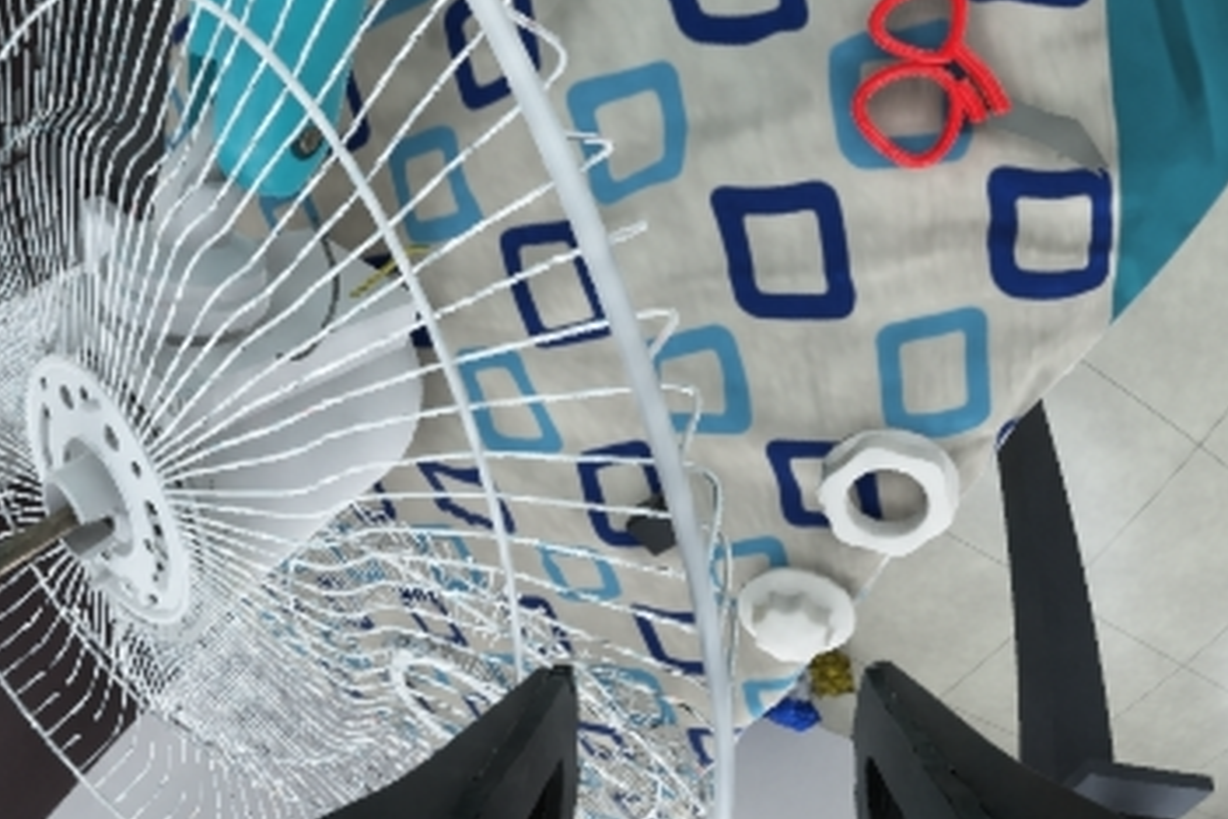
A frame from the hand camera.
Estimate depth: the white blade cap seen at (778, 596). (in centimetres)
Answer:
30.1cm.
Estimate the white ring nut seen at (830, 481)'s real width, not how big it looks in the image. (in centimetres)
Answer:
5.5cm.
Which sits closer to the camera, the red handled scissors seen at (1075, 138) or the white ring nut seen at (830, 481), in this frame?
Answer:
The red handled scissors.
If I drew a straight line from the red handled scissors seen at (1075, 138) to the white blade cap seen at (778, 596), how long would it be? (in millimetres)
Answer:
224mm.
